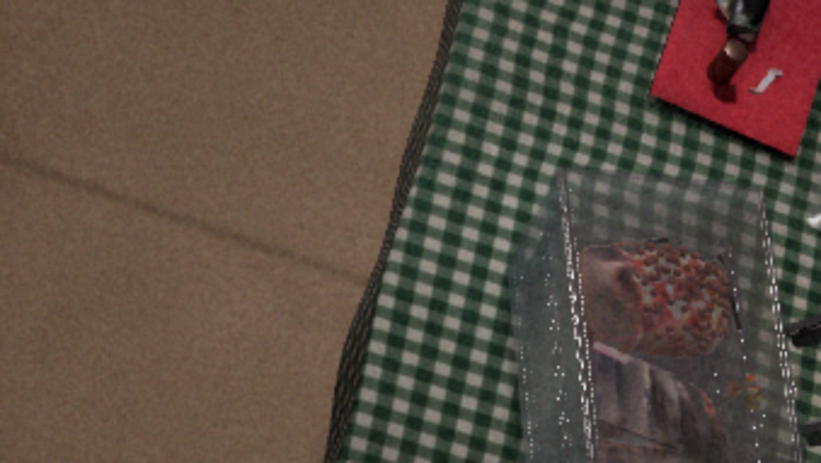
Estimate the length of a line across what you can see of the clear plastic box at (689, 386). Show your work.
Physical size ≈ 14.2 cm
Opposite edges: (520, 402), (801, 376)
Size in pixels = sqrt((801 - 520)^2 + (402 - 376)^2) = 282 px
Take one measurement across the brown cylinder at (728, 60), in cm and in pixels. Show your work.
Physical size ≈ 2.8 cm
Opposite edges: (712, 82), (741, 43)
Size in pixels = sqrt((741 - 712)^2 + (82 - 43)^2) = 49 px
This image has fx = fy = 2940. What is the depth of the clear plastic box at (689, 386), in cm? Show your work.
Distance = focal length * physical size / size in pixels = 2940 * 14.2 / 282 = 148.0 cm
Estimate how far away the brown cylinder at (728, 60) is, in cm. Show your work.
Distance = focal length * physical size / size in pixels = 2940 * 2.8 / 49 = 168.0 cm
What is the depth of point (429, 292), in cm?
152.2
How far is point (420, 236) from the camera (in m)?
1.538
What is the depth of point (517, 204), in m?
1.568
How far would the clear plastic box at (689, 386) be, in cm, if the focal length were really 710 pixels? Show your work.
Distance = focal length * physical size / size in pixels = 710 * 14.2 / 282 = 35.8 cm
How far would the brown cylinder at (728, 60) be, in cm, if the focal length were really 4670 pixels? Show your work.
Distance = focal length * physical size / size in pixels = 4670 * 2.8 / 49 = 266.9 cm
